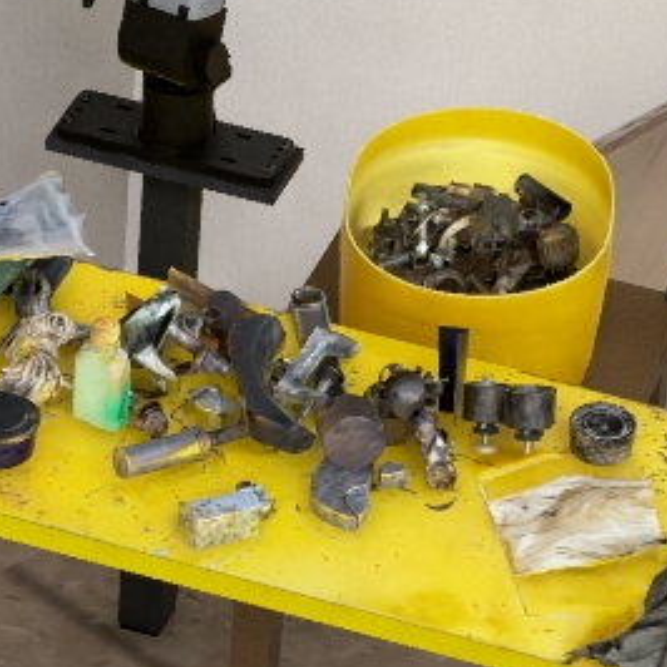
Let me know the depth of the point at (81, 73). Round it.
Answer: 5.0 m
What's the range from the camera to the point at (630, 382)? Round it.
Answer: 4.6 m
How far does the point at (633, 485) lie from the point of view of this shot? Round it.
Answer: 4.2 m
What is the distance between the camera and the point at (249, 324)? Round it.
Answer: 4.3 m
How far is the point at (625, 417) from me, looking through this camera? Round it.
Answer: 4.3 m
Say the depth of the point at (53, 623). Round it.
Answer: 4.9 m
3 m: is the point at (226, 414) farther than that from the camera?
Answer: yes
What's the straight distance from the point at (249, 324) over to the point at (226, 414)? Round it.
Answer: 0.1 m
